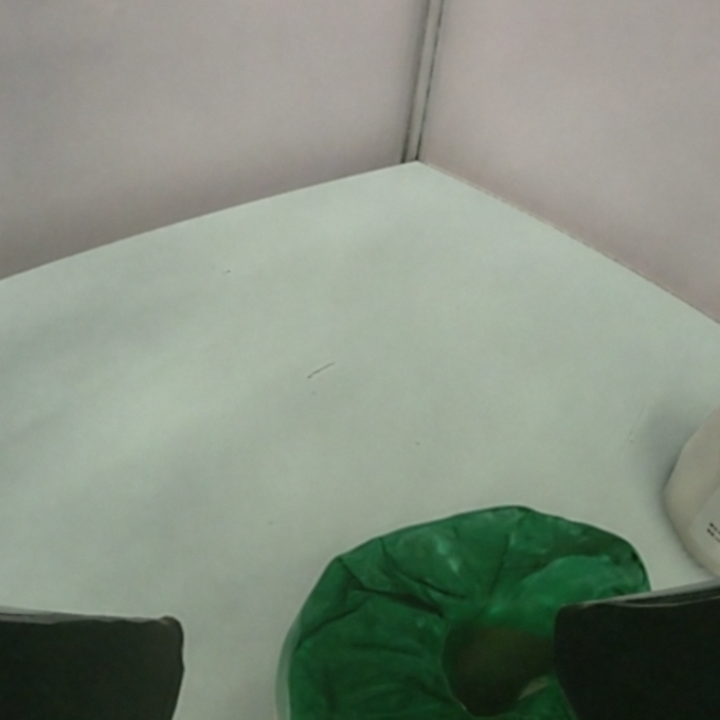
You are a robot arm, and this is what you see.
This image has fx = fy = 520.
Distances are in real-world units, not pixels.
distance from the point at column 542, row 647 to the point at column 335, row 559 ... 6.4 centimetres
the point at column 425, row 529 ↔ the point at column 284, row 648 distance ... 5.4 centimetres
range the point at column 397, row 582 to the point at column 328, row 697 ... 3.7 centimetres
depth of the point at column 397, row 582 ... 13.3 centimetres
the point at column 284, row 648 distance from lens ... 12.2 centimetres
